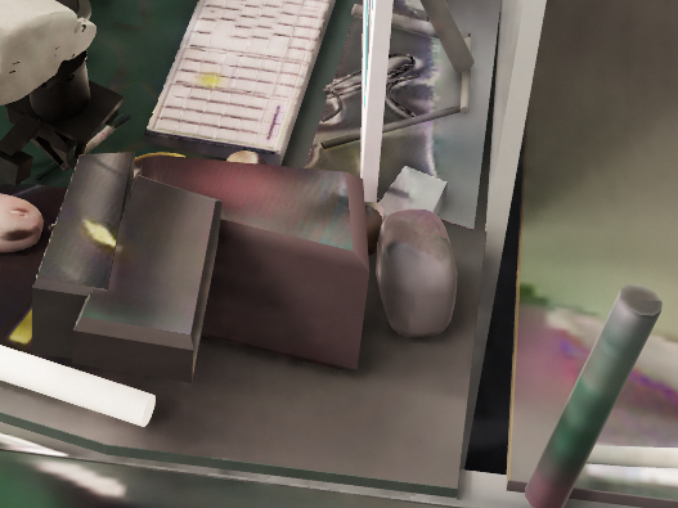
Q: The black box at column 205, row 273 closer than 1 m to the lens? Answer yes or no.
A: No
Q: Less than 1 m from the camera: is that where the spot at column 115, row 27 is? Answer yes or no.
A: No
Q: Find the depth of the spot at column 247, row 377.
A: 2.40 m
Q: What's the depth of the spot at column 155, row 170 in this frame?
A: 2.38 m
